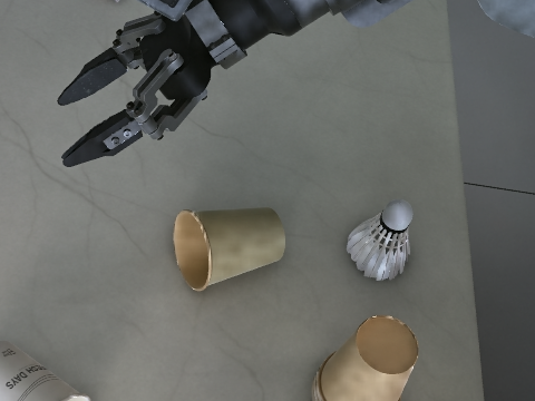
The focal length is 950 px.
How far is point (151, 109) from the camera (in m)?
0.643
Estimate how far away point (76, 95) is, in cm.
74.0
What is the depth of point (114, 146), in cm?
65.8
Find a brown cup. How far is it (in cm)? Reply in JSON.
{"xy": [381, 342], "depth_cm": 74.6}
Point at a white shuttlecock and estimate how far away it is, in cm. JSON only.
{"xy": [389, 263], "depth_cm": 89.1}
